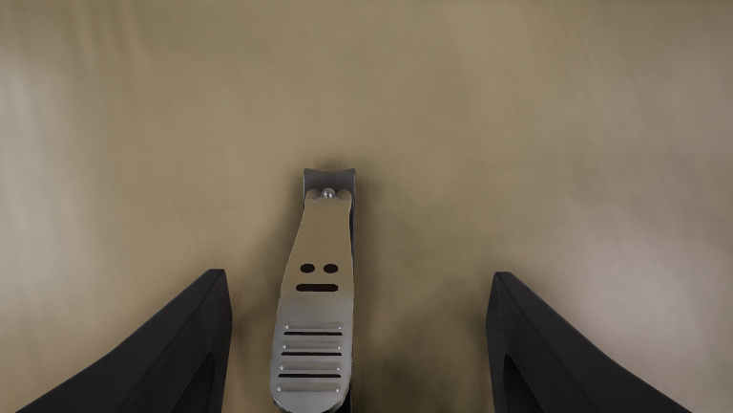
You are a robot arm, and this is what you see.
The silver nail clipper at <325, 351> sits 2.9 in from the camera.
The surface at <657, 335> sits 4.8 in from the camera.
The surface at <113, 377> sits 2.8 in from the camera.
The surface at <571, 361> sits 3.0 in from the camera.
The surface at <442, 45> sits 5.1 in from the camera.
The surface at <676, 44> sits 5.2 in from the camera.
